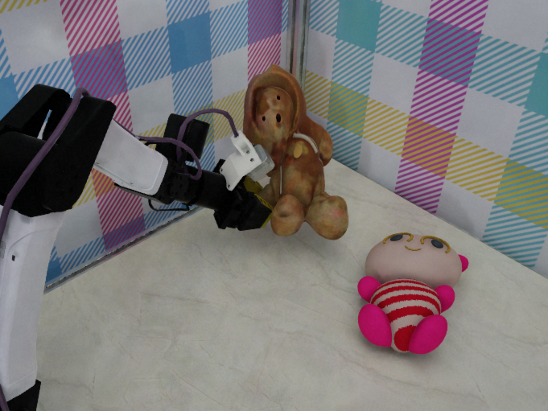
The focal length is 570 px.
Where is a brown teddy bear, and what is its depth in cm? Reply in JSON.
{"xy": [304, 177], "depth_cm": 87.8}
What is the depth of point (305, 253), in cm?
95.2
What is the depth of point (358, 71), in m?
1.04
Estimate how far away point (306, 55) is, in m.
1.13
